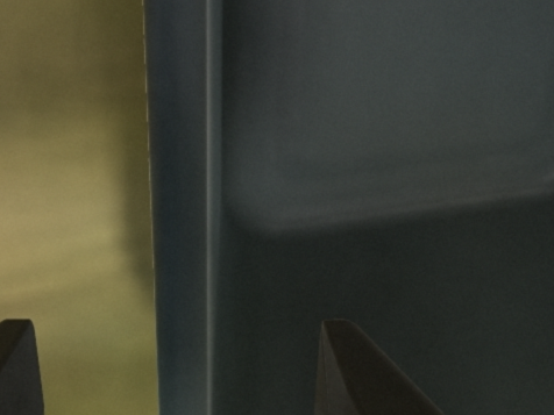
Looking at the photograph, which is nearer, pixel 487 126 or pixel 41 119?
pixel 41 119

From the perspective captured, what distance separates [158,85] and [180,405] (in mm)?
48

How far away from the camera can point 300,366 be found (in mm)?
169

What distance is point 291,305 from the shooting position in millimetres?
178

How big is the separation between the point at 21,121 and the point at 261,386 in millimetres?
63

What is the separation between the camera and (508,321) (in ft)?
0.596

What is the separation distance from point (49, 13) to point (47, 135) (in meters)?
0.023

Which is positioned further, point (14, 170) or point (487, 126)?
point (487, 126)

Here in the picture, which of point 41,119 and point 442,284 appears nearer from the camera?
point 41,119

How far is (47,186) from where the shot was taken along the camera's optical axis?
17.0 cm

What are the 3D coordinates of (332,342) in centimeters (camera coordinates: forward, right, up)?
(8.3, 0.5, -1.2)

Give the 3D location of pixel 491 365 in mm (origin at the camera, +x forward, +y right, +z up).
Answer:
(174, 39, -29)

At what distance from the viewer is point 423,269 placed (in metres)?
0.188

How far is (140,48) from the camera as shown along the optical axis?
0.161 metres

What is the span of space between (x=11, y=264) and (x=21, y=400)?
9.8 cm

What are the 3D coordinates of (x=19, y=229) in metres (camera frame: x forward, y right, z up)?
(0.173, -0.049, -0.004)

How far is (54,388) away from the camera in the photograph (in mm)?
197

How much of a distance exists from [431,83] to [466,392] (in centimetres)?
5.9

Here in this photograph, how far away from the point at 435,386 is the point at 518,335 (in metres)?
0.021

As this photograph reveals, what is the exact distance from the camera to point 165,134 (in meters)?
0.105

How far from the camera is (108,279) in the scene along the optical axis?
18.6cm
